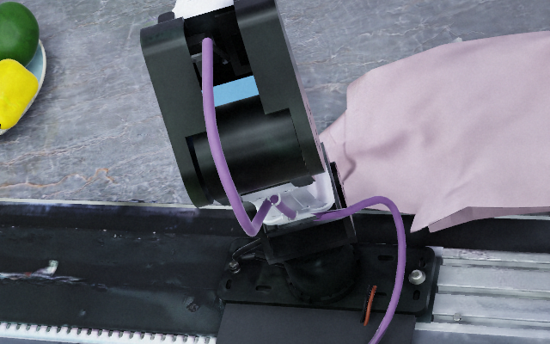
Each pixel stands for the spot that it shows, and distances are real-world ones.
What is the direct line distance between the spot at pixel <356, 316> and the spot at pixel <482, 58>? Reply in plain English. My estimate is 0.28m.
What is the direct line distance between the spot at pixel <23, 19> and the spot at pixel <314, 218>? Reply in plain English. My estimate is 0.52m.
What is the direct line distance between the spot at pixel <472, 28> and the spot at pixel <320, 110>? Reply in plain English. My estimate is 0.18m.
How far is the spot at pixel <314, 218> from where the picture was taken? Reply in plain English. Around 1.08m.
Verify: the spot at pixel <356, 316> has smaller depth from the camera than the spot at pixel <248, 198>. Write 1 for yes and 0 for no. 0
Is the spot at pixel <23, 19> or is the spot at pixel <482, 58> the farther one from the camera? Reply in plain English. The spot at pixel <23, 19>, it's more distant.
What is the distance between the camera and the spot at pixel <472, 28>? Reply in plain English. I'd say 1.35m.
